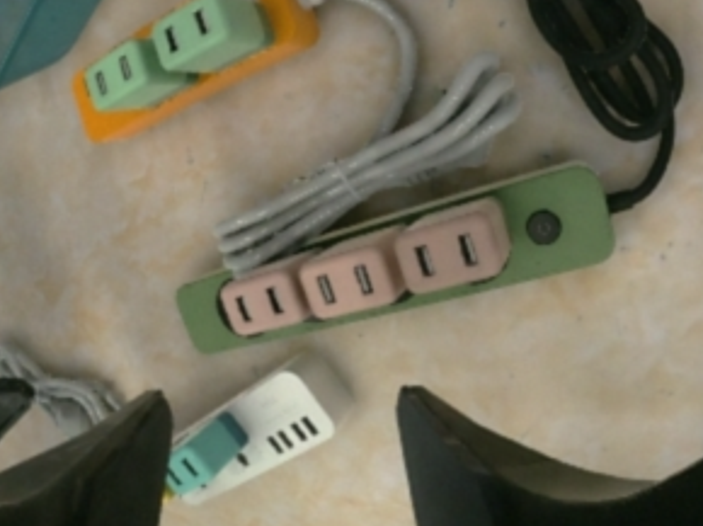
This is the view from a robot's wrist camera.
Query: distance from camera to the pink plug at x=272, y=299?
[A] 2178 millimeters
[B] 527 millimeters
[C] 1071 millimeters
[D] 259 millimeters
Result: D
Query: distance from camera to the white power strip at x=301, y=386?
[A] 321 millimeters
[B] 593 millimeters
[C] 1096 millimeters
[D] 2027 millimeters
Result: A
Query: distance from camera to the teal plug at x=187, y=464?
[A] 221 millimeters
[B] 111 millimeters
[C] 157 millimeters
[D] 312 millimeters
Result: D
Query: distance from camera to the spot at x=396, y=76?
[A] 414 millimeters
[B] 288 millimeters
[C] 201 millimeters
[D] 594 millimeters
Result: B
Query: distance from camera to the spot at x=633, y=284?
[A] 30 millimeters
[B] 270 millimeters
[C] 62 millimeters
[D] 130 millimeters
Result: B
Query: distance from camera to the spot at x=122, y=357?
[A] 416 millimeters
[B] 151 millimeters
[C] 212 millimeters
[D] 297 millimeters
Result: A
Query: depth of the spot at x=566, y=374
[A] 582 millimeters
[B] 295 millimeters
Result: B
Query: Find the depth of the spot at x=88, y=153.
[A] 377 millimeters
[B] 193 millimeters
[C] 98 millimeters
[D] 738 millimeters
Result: A
